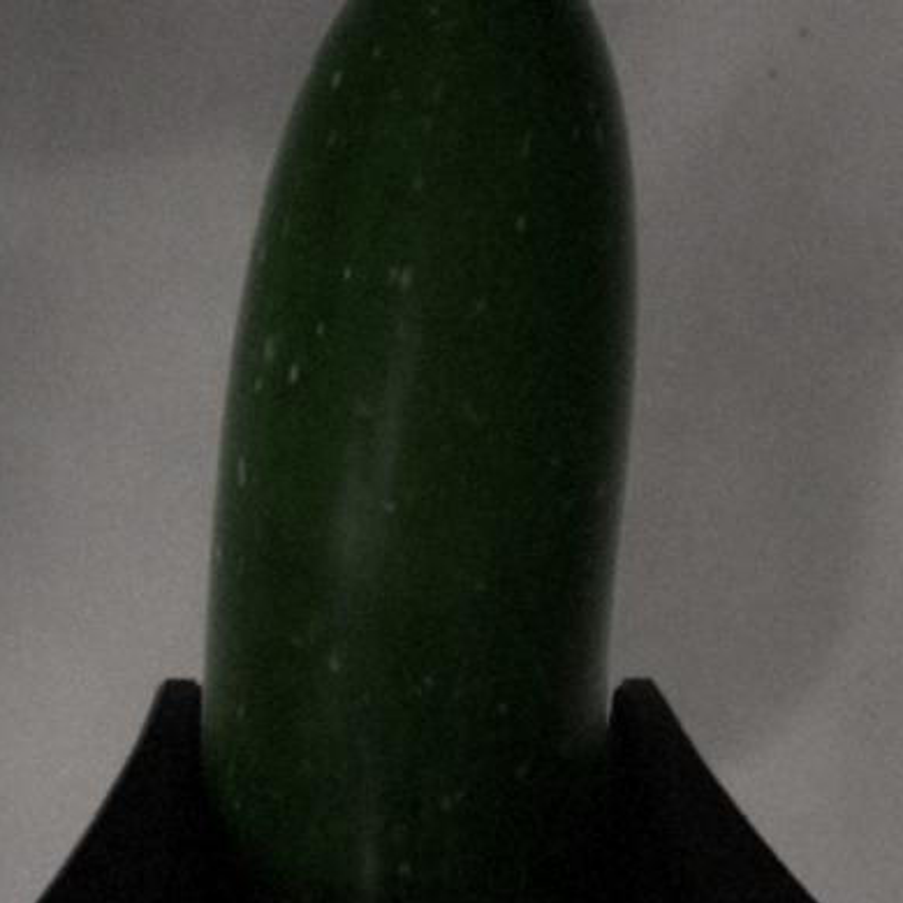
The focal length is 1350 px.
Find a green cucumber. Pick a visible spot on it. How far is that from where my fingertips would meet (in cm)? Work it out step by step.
Where the fingertips would meet: pixel (400, 742), depth ~ 15.4 cm
Green cucumber: pixel (378, 380), depth ~ 10.7 cm
Ahead = object depth - fingertip depth = 10.7 - 15.4 = -4.7 cm
Right of the fingertips ~ -0.4 cm
Down from the fingertips ~ -3.5 cm
Straight-line distance = sqrt(ahead**2 + right**2 + down**2) = sqrt((-4.7)**2 + (-0.4)**2 + (-3.5)**2) = 5.9 cm
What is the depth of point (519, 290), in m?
0.105
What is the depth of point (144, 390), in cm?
21.3
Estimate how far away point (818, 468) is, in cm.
21.5
